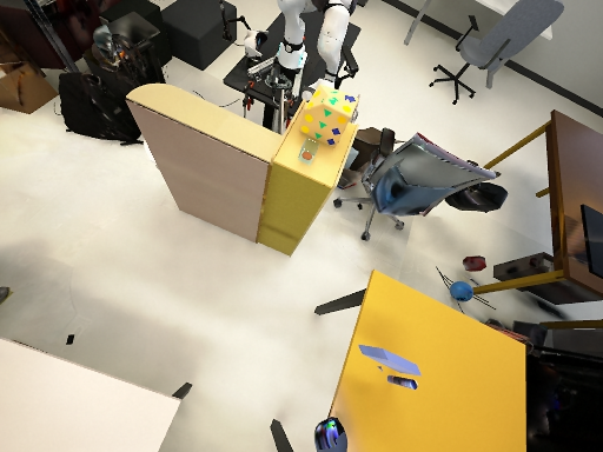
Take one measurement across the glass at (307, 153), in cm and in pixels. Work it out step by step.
Physical span ~ 9.2 cm
Opposite edges: (303, 162), (313, 140)
Span in pixels = sqrt((313 - 303)**2 + (162 - 140)**2) = 24 px
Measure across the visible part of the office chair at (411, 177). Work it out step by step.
Physical span ~ 66.6 cm
Opposite edges: (384, 127), (429, 211)
Span in pixels = sqrt((429 - 384)**2 + (211 - 127)**2) = 95 px
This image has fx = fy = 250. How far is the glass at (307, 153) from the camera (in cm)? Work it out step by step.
Distance = focal length * physical span / span in pixels = 250 * 9.2 / 24 = 95.8 cm
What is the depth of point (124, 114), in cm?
187.2
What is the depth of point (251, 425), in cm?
146.6
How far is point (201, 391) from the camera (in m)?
1.477
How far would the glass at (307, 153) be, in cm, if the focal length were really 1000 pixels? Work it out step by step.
Distance = focal length * physical span / span in pixels = 1000 * 9.2 / 24 = 383.3 cm
